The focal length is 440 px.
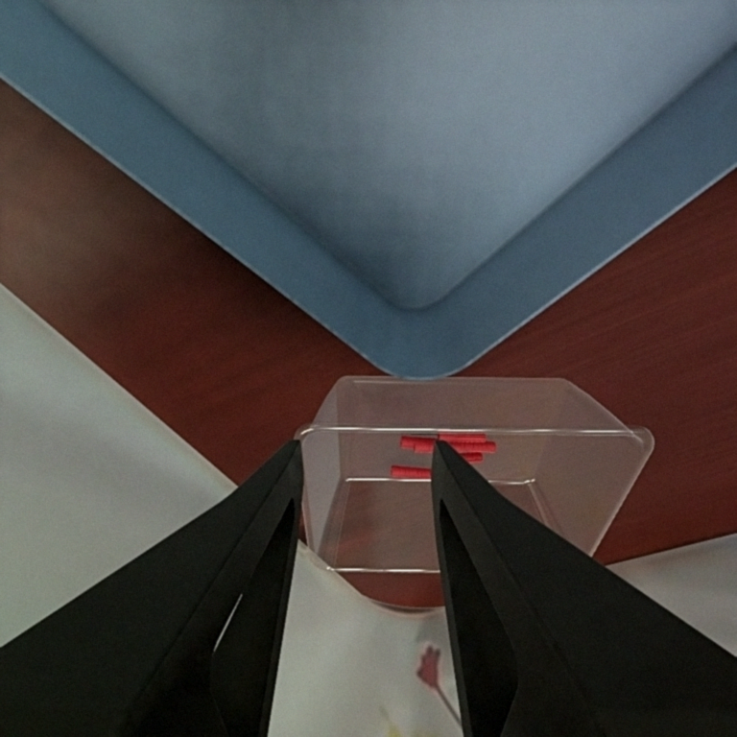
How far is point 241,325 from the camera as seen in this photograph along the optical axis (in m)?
0.200

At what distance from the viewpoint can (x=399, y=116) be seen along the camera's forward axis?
147 mm

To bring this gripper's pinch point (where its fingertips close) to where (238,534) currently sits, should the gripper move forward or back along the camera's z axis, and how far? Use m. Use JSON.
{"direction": "back", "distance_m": 0.049}

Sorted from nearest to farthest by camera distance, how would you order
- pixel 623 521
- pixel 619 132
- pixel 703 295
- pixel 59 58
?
pixel 59 58 < pixel 619 132 < pixel 703 295 < pixel 623 521

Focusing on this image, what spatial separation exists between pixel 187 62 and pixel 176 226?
0.057 m

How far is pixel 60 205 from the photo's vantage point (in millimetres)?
169

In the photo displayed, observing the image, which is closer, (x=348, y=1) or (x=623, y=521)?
(x=348, y=1)

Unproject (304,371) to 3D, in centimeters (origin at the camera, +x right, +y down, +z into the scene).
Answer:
(-3.2, 0.2, 21.6)

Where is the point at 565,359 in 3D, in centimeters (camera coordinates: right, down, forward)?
(9.5, -0.4, 21.0)

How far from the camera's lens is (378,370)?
0.706 feet

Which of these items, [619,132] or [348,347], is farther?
[348,347]

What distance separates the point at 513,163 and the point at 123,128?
0.128 meters

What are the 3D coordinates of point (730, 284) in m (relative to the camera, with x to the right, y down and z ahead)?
(0.154, -0.036, 0.185)

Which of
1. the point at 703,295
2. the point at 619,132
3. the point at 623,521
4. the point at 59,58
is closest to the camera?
the point at 59,58

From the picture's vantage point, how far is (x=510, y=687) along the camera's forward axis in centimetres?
8.2

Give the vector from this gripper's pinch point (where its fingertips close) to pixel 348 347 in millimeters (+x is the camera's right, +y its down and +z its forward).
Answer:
(-9, -33, 92)

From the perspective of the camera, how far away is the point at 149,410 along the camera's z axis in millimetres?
233

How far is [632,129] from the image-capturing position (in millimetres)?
149

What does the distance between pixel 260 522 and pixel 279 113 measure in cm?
13.4

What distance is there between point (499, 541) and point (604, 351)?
0.567ft

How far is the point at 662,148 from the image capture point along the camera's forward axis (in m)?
0.138

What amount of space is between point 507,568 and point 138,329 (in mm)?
196

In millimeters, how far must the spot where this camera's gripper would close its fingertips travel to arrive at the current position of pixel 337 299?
70

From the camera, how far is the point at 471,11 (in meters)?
0.131

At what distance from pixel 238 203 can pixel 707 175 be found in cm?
14.4

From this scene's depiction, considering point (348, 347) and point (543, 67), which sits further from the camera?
point (348, 347)

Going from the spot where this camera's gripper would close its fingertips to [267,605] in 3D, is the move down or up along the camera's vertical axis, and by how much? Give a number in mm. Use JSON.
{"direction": "down", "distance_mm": 26}
